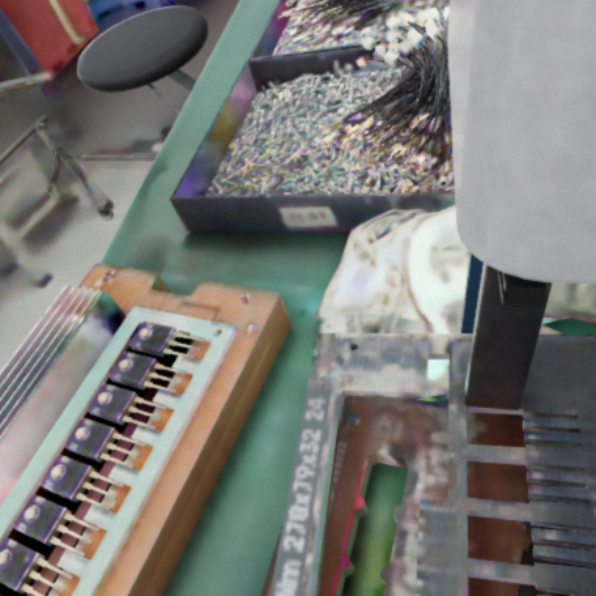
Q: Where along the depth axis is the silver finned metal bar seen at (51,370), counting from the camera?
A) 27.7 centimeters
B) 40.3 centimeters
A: A
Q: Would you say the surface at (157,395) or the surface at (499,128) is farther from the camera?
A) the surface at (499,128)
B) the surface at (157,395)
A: B
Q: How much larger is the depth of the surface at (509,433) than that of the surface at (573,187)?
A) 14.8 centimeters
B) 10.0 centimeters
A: A
